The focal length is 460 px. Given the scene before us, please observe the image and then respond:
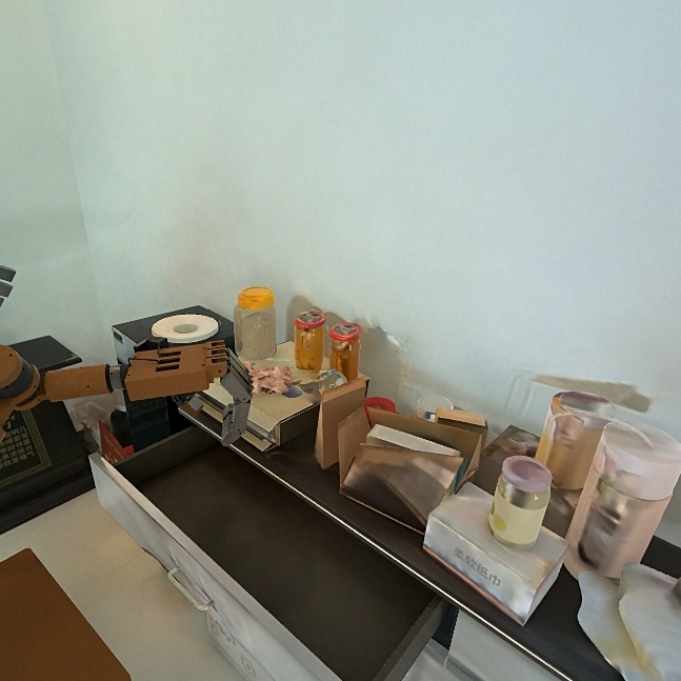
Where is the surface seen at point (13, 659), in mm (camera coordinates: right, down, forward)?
(-779, 764, 1113)

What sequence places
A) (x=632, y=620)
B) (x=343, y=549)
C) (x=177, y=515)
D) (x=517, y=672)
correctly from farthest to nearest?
(x=177, y=515), (x=343, y=549), (x=517, y=672), (x=632, y=620)

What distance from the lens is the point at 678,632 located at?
21.57 inches

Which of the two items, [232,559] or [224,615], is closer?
[224,615]

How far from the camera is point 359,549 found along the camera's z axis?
0.880 meters

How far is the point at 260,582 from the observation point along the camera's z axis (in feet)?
2.654

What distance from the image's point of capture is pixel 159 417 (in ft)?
4.263

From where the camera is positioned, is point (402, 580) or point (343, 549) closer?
point (402, 580)

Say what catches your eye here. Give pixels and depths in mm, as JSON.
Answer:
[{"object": "white ring", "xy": [175, 324], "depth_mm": 1353}, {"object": "pink cylindrical container", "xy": [615, 525], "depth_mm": 634}, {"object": "cardboard box", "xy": [364, 477], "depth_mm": 810}, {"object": "white tissue box", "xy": [457, 548], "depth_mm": 685}]

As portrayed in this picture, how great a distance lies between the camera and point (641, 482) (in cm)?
59.9

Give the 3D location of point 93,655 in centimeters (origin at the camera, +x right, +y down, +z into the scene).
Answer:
(-59.9, 76.8, 112.7)

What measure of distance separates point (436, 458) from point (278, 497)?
1.342 ft

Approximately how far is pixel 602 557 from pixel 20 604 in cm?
141.3

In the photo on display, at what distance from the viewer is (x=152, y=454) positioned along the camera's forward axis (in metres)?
1.018

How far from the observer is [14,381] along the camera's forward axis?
685 millimetres

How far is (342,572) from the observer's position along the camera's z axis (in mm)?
834

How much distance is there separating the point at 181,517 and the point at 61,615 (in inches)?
24.07

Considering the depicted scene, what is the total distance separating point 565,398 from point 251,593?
622mm
